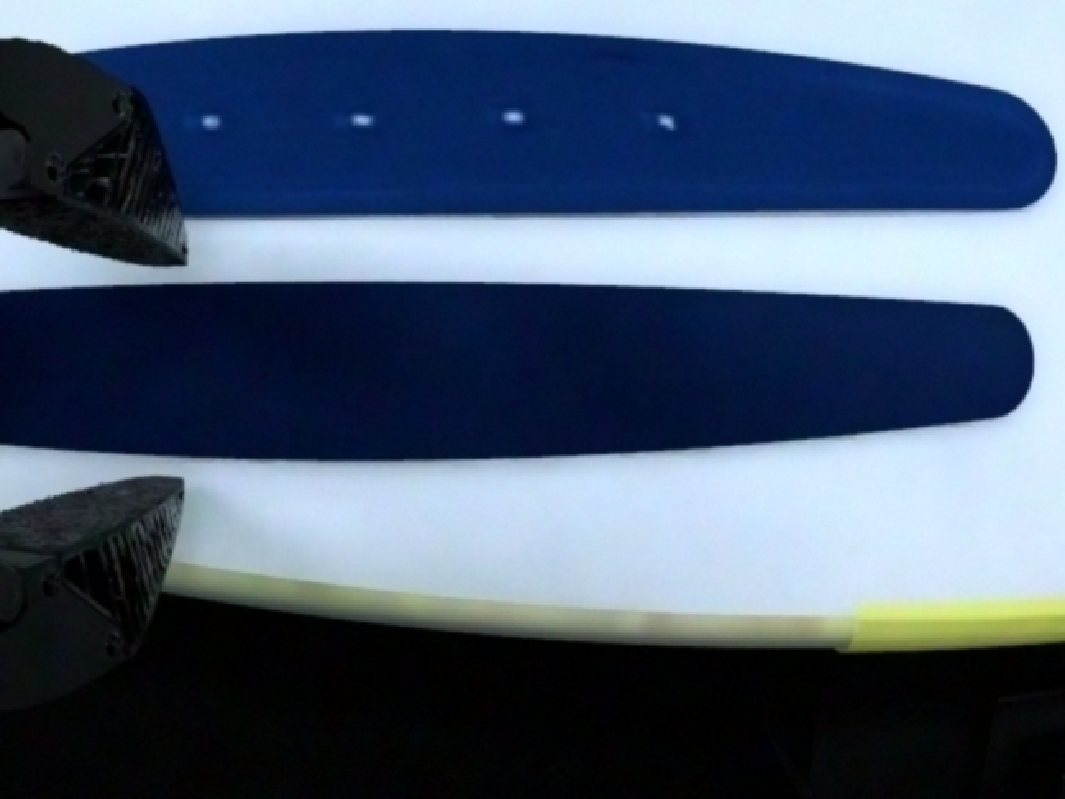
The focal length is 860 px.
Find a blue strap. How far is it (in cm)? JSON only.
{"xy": [762, 361], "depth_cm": 19.4}
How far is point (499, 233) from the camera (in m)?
0.200
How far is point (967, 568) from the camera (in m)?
0.193
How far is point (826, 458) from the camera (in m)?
0.195
